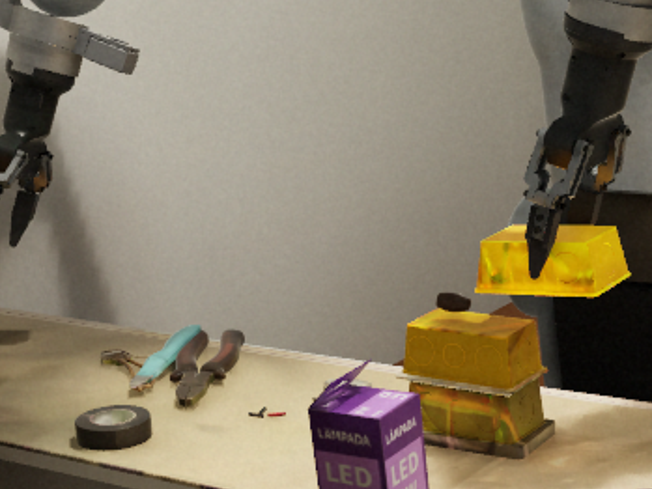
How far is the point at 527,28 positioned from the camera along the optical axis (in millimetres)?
1540

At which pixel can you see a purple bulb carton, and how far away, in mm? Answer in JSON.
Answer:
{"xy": [357, 458], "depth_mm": 1039}

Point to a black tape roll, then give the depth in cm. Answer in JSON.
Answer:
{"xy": [107, 432], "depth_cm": 127.6}

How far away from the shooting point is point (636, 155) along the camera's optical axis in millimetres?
1493

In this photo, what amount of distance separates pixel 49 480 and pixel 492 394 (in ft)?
1.386

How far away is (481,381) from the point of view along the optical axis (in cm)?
121.9

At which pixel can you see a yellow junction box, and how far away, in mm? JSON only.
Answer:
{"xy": [585, 275], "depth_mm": 1146}

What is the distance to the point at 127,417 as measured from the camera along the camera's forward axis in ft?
4.343

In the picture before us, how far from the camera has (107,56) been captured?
147.0 cm

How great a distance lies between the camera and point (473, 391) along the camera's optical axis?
1.218 metres

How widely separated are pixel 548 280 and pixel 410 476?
8.05 inches

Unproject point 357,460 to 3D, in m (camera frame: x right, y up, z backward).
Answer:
(0.022, -0.150, -1.039)

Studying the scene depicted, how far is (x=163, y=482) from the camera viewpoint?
122.0 centimetres

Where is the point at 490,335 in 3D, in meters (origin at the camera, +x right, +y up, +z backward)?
(0.132, -0.073, -1.210)

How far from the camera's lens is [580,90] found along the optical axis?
112.5 centimetres
